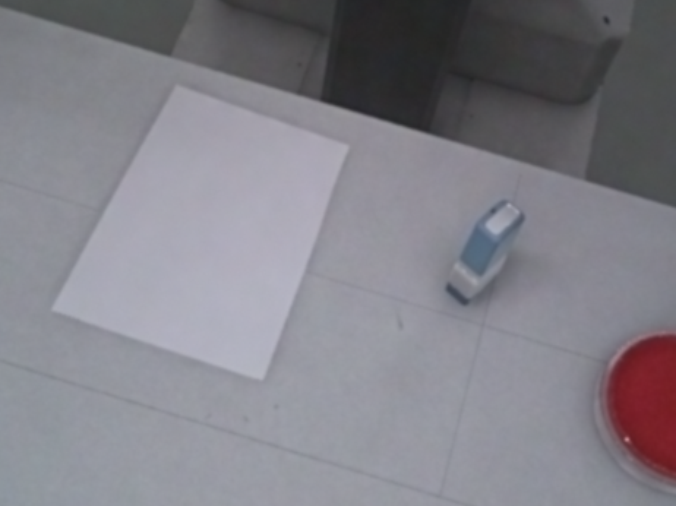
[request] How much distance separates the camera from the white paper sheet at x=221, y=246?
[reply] Approx. 48.5 cm.
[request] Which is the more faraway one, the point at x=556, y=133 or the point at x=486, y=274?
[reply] The point at x=556, y=133.
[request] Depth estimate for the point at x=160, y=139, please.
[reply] Approx. 51.3 cm.
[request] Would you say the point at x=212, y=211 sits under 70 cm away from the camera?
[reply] Yes.
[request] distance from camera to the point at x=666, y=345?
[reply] Approx. 47.4 cm.
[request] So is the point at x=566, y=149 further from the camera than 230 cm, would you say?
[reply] No.
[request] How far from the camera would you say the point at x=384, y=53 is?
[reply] Approx. 99.0 cm.
